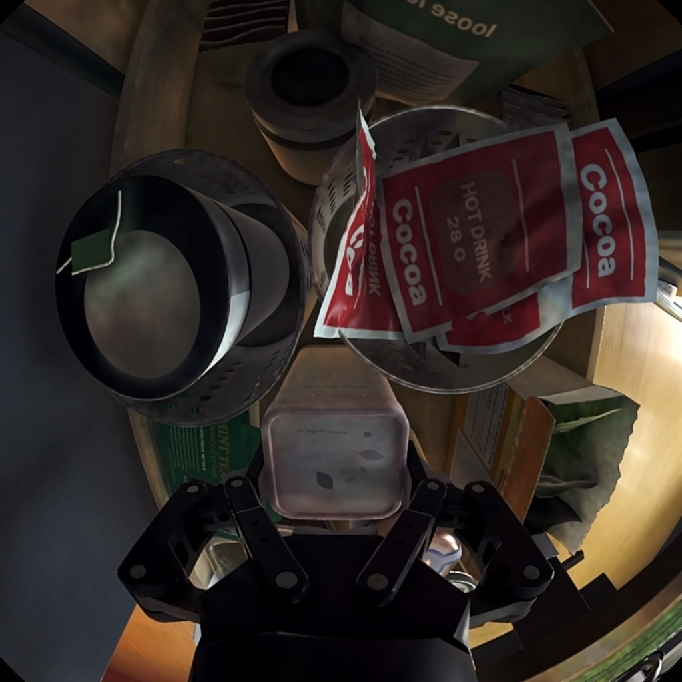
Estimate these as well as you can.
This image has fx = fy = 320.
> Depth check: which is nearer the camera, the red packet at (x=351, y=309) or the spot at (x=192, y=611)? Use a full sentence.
Between the red packet at (x=351, y=309) and the spot at (x=192, y=611), the one more in the foreground is the spot at (x=192, y=611).
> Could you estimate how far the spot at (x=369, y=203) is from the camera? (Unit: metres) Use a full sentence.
The z-distance from the camera to the spot at (x=369, y=203) is 0.122m.
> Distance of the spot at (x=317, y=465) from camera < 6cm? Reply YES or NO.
NO
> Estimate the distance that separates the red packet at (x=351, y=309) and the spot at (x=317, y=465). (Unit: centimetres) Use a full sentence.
The 3D distance between the red packet at (x=351, y=309) and the spot at (x=317, y=465) comes to 7.3cm.
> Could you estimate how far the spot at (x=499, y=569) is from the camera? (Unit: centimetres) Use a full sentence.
The spot at (x=499, y=569) has a depth from the camera of 7.5cm.
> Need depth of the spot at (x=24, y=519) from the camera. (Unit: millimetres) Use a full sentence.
From the lens, the spot at (x=24, y=519) is about 89mm away.
